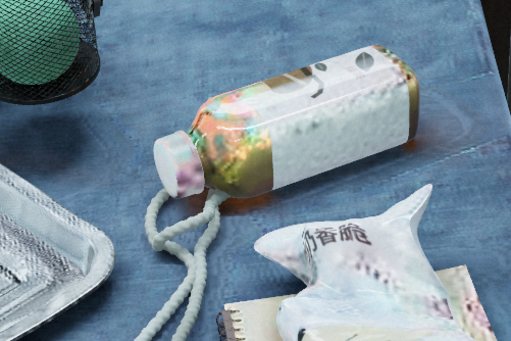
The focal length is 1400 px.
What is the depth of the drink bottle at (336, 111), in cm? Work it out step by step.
Actual size ≈ 15.4 cm
Opposite edges: (200, 157), (419, 84)
Apparent size = √((419 − 200)² + (157 − 84)²) = 231 px
Depth = focal length × actual size / apparent size = 1400 × 15.4 / 231 = 93.3 cm
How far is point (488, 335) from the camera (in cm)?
77.7
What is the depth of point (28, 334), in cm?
83.0
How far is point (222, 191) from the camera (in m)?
0.904
